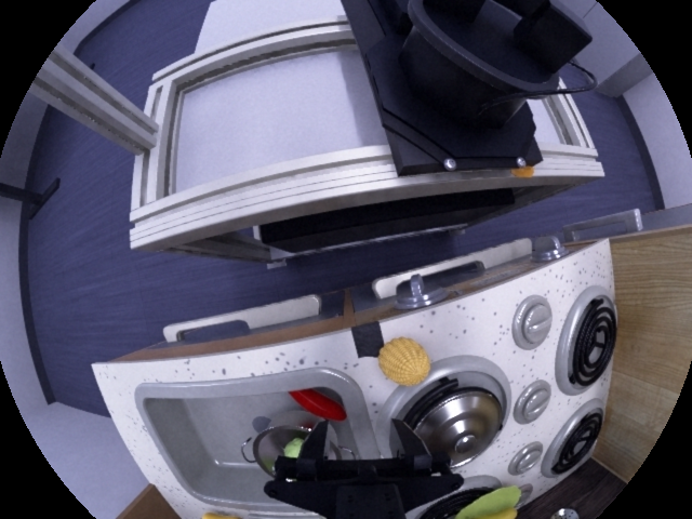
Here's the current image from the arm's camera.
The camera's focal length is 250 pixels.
The spot at pixel (386, 346) vs the spot at pixel (83, 193), which is nearer the lens? Format: JSON

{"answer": "spot at pixel (386, 346)"}

Is the spot at pixel (427, 207) nearer the camera than the spot at pixel (450, 182), or is it the reverse? Format: JSON

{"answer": "spot at pixel (450, 182)"}

camera to the spot at pixel (542, 385) distance pls
(in mm) Format: JSON

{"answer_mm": 180}

What's the z-distance of the dial located at (535, 317) from the camera? (in mm) Format: JSON

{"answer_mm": 178}

From this vantage point, how far off is the spot at pixel (175, 391)? (in mm) Format: JSON

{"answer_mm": 181}

